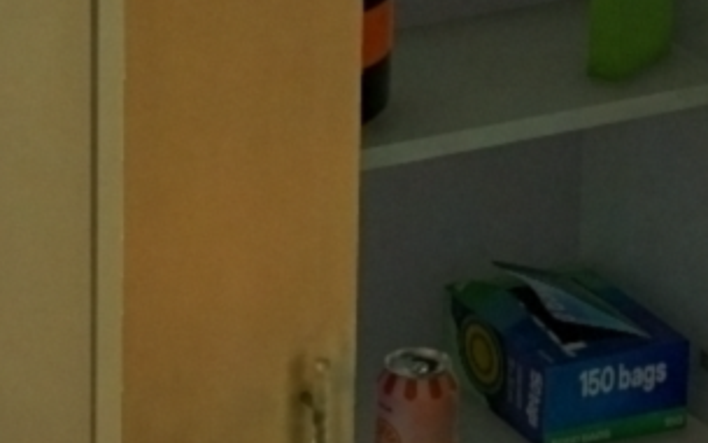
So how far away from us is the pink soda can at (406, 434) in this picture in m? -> Depth: 4.37 m.
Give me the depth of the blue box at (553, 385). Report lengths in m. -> 4.49 m from the camera.
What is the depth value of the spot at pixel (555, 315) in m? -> About 4.52 m.
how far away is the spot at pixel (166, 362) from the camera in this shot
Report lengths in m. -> It's roughly 4.17 m from the lens.
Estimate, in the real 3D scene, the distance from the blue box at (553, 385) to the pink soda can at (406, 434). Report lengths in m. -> 0.18 m or so.
